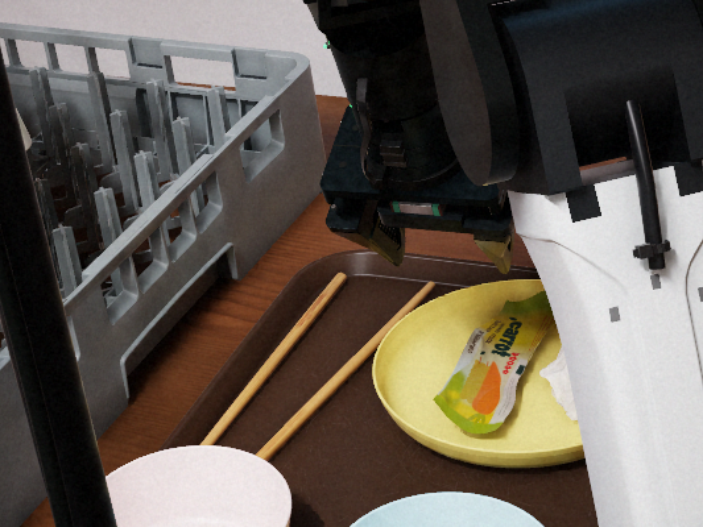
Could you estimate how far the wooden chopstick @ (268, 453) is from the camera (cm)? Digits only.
104.8
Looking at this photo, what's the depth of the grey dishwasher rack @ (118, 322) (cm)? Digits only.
110.1
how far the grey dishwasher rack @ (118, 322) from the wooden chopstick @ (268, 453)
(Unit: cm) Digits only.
13.5
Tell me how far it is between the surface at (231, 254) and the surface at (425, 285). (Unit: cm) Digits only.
13.9
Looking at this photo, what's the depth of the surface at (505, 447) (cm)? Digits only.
103.6
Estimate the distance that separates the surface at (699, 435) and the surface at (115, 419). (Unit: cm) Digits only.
57.3
